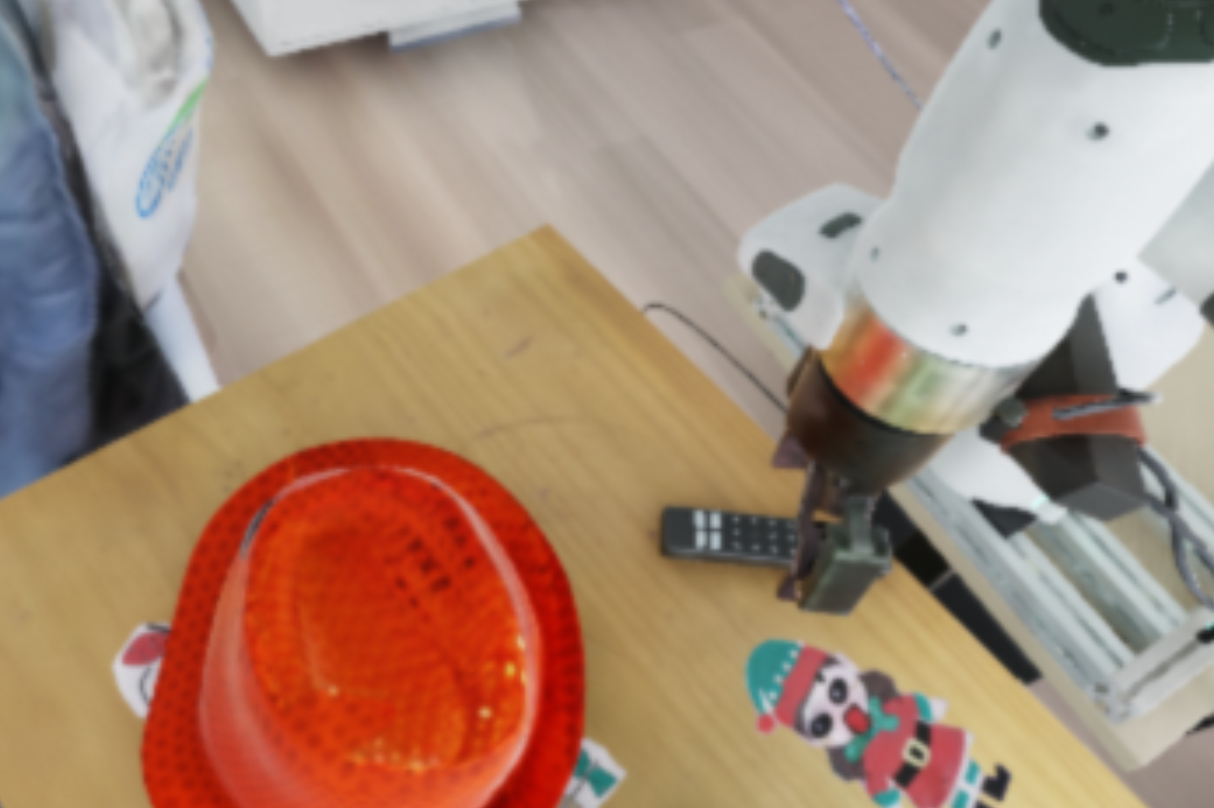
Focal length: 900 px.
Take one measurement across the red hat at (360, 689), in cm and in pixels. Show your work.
True span ≈ 22.3 cm
Endpoints: (167, 637), (580, 748)
Apparent span = √((580 − 167)² + (748 − 637)²) = 428 px
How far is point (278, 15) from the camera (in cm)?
205.1
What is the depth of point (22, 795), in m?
0.458
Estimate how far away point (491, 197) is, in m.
2.060
